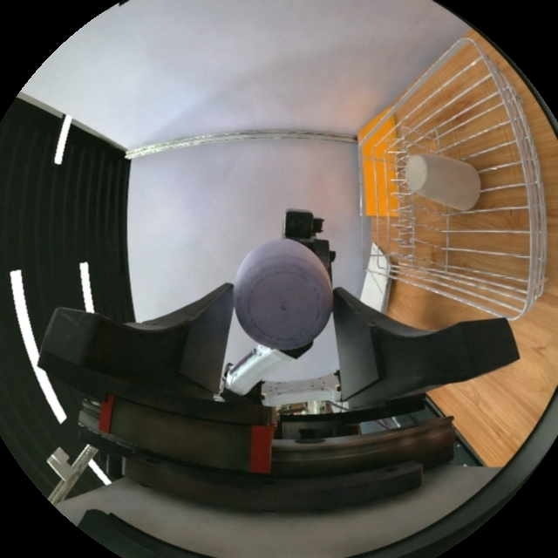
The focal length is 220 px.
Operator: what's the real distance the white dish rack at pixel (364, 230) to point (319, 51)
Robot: approximately 42.8 centimeters
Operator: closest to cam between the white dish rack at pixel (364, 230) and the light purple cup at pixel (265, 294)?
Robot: the light purple cup
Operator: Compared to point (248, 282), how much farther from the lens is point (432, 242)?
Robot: approximately 25.9 centimeters
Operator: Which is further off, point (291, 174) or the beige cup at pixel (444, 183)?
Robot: point (291, 174)
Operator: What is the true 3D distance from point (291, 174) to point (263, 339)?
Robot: approximately 72.9 centimeters
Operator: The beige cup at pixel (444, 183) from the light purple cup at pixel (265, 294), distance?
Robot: approximately 27.5 centimeters
